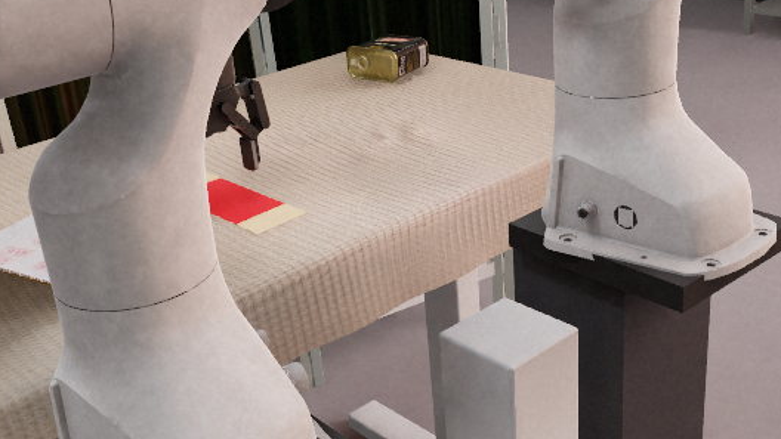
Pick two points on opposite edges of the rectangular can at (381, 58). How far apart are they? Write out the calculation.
Physical size ≈ 12.7 cm
Edge pixels: (346, 58), (428, 58)
Apparent size = 428 − 346 = 82 px
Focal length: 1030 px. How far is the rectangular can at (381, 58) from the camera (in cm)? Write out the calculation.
Depth = focal length × physical size / apparent size = 1030 × 12.7 / 82 = 159.5 cm
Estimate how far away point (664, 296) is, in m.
0.890
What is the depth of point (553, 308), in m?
1.031
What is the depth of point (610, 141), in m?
0.923
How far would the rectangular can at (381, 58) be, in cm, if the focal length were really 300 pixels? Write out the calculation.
Depth = focal length × physical size / apparent size = 300 × 12.7 / 82 = 46.5 cm
